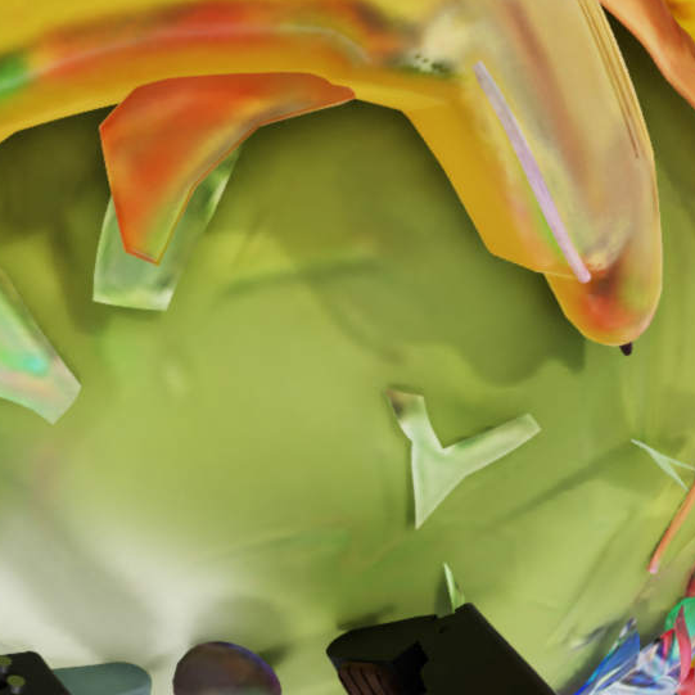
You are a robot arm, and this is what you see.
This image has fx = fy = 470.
1. Looking at this photo, what's the depth of the green paper scrap near (472, 455) (mm)?
Roughly 85 millimetres.
2. Who's closer to the camera, the spot at (140, 274) or the spot at (613, 682)?
The spot at (140, 274) is closer to the camera.
3. Of the spot at (395, 653) and the spot at (179, 77), which has the smaller depth?
The spot at (179, 77), it seems.
4. Distance of the spot at (228, 81) from the lens (mm)?
The camera is 43 millimetres from the spot at (228, 81).
5. Guess how far the dark brown ovoid near (204, 681) is from the lens. In mm, please.
Looks like 77 millimetres.
6. What distance separates the spot at (32, 404) from the camera (mm)?
Somewhere near 62 millimetres.
7. How far does the spot at (400, 685) lie from the point of view of this shot (mm)?
It's about 77 millimetres away.
